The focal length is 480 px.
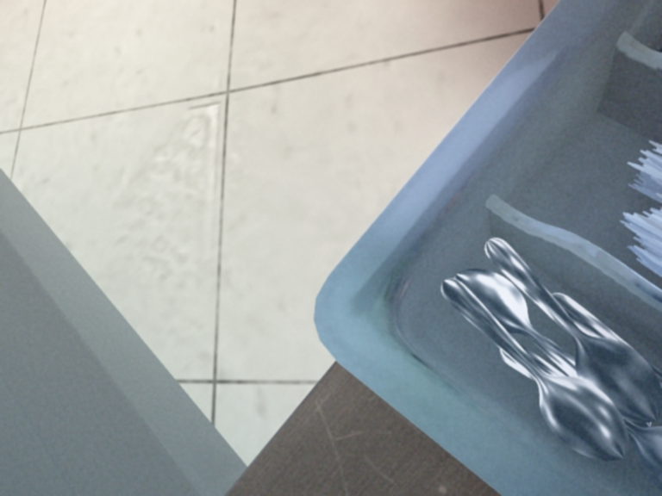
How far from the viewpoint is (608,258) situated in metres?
0.259

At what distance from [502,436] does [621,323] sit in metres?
0.130

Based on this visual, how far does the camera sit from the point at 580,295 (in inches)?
12.52

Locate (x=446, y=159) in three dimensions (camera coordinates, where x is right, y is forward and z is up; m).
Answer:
(0.067, 0.277, 0.051)

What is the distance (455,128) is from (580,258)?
0.103 m

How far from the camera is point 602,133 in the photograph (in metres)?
0.339

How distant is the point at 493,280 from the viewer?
13.14 inches

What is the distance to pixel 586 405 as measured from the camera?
293mm

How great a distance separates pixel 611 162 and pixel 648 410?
0.164 m

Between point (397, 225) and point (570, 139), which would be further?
point (570, 139)

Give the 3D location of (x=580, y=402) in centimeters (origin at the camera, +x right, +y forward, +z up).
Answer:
(15.5, 29.5, -9.6)

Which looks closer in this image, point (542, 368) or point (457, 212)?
point (457, 212)

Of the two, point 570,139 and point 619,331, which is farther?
point 570,139

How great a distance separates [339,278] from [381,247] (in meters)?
0.031

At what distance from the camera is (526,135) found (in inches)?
11.45

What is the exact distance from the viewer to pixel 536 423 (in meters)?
0.298

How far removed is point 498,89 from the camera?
0.276 m

